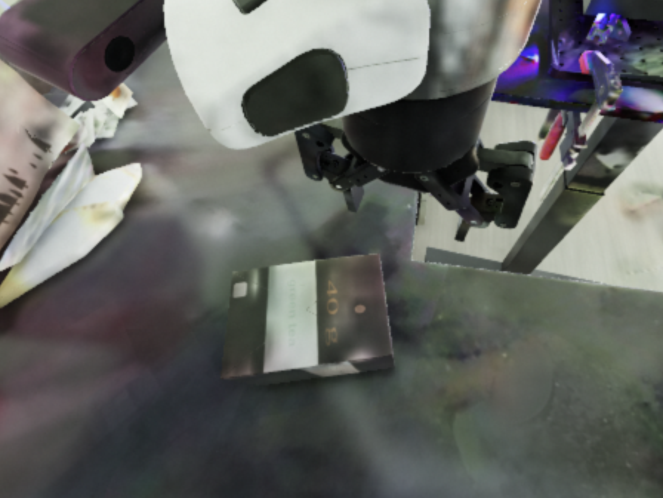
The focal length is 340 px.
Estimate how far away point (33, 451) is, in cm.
30.6
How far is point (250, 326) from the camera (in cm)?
26.6
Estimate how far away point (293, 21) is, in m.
0.087
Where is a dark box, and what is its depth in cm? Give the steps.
Location: (286, 343)
Endpoints: (226, 331), (387, 309)
Span in the image = √((387 - 226)² + (331 - 309)²) = 162 px
Physical span ≈ 12.8 cm
Depth = focal length × physical span / span in the image = 340 × 12.8 / 162 = 26.9 cm
